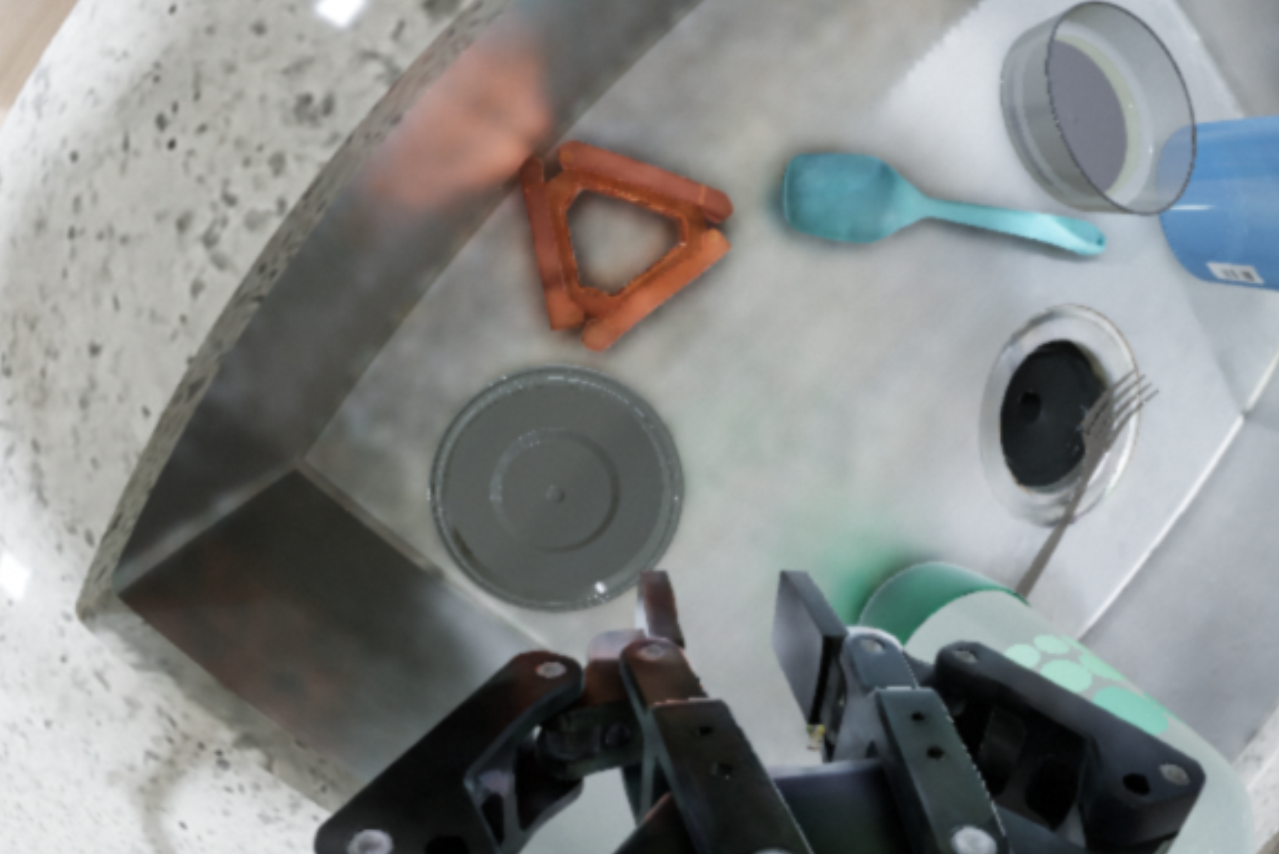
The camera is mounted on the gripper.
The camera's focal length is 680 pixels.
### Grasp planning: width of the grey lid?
10.9cm

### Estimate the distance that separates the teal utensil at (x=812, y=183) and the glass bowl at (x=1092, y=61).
17.9cm

